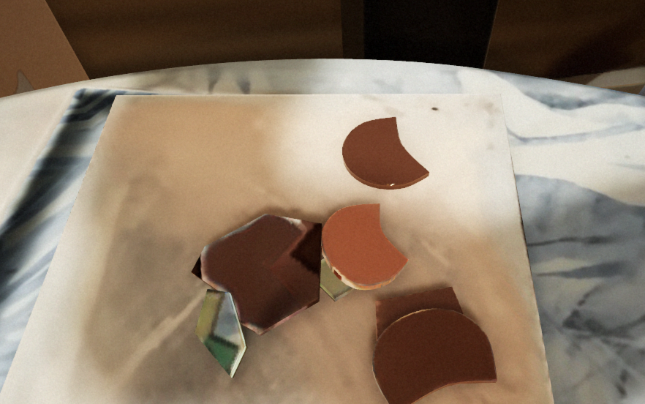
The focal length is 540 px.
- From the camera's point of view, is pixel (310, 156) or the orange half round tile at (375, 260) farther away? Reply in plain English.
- Pixel (310, 156) is deeper.
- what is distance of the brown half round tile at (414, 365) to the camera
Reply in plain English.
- Around 211 mm.
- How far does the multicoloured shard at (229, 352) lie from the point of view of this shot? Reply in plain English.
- It's roughly 222 mm from the lens.
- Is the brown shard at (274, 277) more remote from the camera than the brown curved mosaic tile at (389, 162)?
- No.
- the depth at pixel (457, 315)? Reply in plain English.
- Pixel (457, 315) sits about 221 mm away.
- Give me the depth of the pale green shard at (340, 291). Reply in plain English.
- That's 236 mm.
